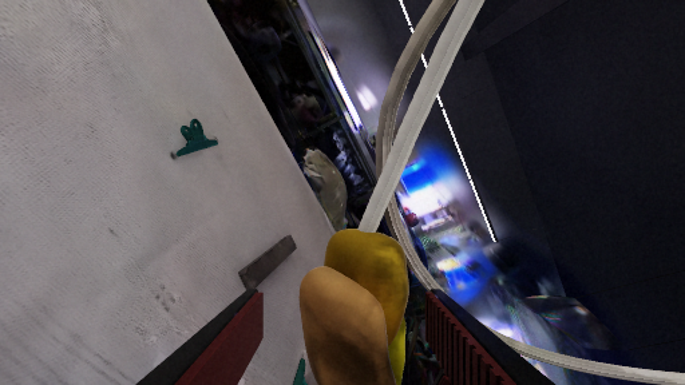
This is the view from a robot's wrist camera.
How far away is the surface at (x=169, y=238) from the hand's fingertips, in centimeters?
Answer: 42.9
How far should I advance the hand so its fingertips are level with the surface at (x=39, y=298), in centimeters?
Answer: 15.0
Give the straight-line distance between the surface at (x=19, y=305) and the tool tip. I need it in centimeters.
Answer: 36.4
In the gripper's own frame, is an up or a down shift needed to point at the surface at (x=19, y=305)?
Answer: down
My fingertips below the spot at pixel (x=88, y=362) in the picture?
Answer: no
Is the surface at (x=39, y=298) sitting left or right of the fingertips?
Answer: left
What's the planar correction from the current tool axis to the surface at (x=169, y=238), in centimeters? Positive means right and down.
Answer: (-29.8, 2.1)
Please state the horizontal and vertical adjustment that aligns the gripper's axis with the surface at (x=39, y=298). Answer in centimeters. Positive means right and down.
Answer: (-32.9, 5.8)
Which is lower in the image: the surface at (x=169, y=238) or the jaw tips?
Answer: the jaw tips
